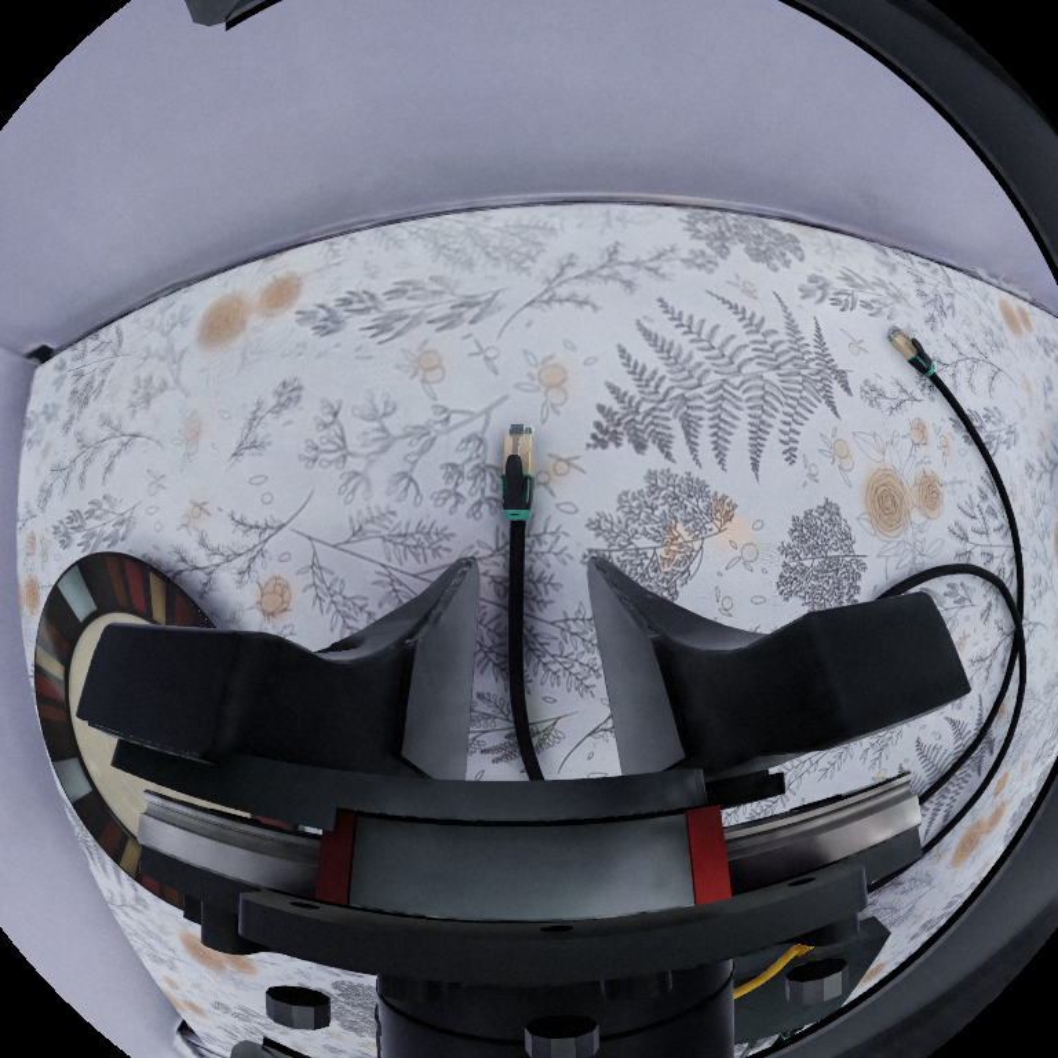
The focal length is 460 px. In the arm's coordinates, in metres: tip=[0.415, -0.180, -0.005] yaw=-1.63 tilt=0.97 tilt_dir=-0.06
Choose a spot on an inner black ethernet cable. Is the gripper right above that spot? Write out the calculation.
Inner black ethernet cable: at (517, 536)
Going straight down, the gripper lands at: (530, 551)
Offset right in the picture ≈ -0.005 m
Offset up in the picture ≈ 0.006 m
Picture right, in the arm's axes = (cos(yaw), sin(yaw)) = (cos(-1.63), sin(-1.63)) = (-0.059, -0.998)
Picture up, in the arm's axes = (-sin(yaw), cos(yaw)) = (0.998, -0.059)
Move = offset right * picture right + offset up * picture up = -0.005 * (-0.059, -0.998) + 0.006 * (0.998, -0.059) = (0.006, 0.005) m
Goal = tip + move = (0.415, -0.180) + (0.006, 0.005) = (0.421, -0.175) m
Length of the move = sqrt(0.006^2 + 0.005^2) = 0.008 m
Lined up (within 0.02 m)? 0.008 < 0.02, so yes
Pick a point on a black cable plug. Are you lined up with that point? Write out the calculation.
Black cable plug: at (514, 438)
Going straight down, the gripper lands at: (530, 551)
Offset right in the picture ≈ -0.005 m
Offset up in the picture ≈ 0.046 m
Picture right, in the arm's axes = (cos(yaw), sin(yaw)) = (cos(-1.63), sin(-1.63)) = (-0.059, -0.998)
Picture up, in the arm's axes = (-sin(yaw), cos(yaw)) = (0.998, -0.059)
Move = offset right * picture right + offset up * picture up = -0.005 * (-0.059, -0.998) + 0.046 * (0.998, -0.059) = (0.046, 0.002) m
Goal = tip + move = (0.415, -0.180) + (0.046, 0.002) = (0.461, -0.178) m
Length of the move = sqrt(0.046^2 + 0.002^2) = 0.046 m
Lined up (within 0.02 m)? 0.046 >= 0.02, so no
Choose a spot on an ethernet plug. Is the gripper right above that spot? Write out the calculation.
Ethernet plug: at (912, 349)
Going straight down, the gripper lands at: (530, 551)
Offset right in the picture ≈ 0.239 m
Offset up in the picture ≈ 0.108 m
Picture right, in the arm's axes = (cos(yaw), sin(yaw)) = (cos(-1.63), sin(-1.63)) = (-0.059, -0.998)
Picture up, in the arm's axes = (-sin(yaw), cos(yaw)) = (0.998, -0.059)
Move = offset right * picture right + offset up * picture up = 0.239 * (-0.059, -0.998) + 0.108 * (0.998, -0.059) = (0.094, -0.245) m
Goal = tip + move = (0.415, -0.180) + (0.094, -0.245) = (0.509, -0.425) m
Length of the move = sqrt(0.094^2 + (-0.245)^2) = 0.262 m
Lined up (within 0.02 m)? 0.262 >= 0.02, so no
